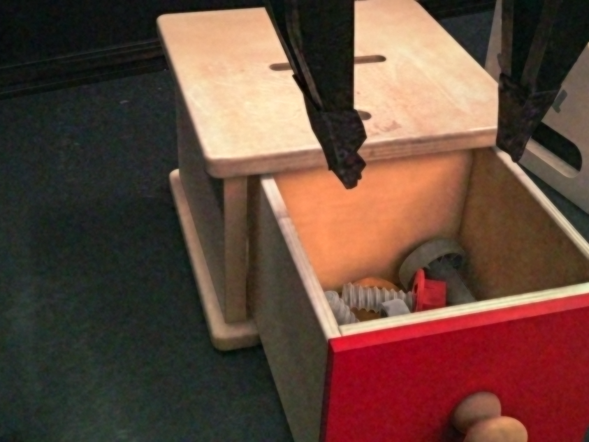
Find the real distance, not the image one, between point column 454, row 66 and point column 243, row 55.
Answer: 10 centimeters
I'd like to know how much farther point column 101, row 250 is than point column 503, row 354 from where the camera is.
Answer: 17 centimeters
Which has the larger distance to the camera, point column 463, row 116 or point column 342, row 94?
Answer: Point column 463, row 116
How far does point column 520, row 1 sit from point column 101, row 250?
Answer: 26 centimeters
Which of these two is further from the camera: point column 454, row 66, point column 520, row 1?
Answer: Point column 454, row 66
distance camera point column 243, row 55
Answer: 40 centimeters
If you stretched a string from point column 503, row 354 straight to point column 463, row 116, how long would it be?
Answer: 12 centimeters
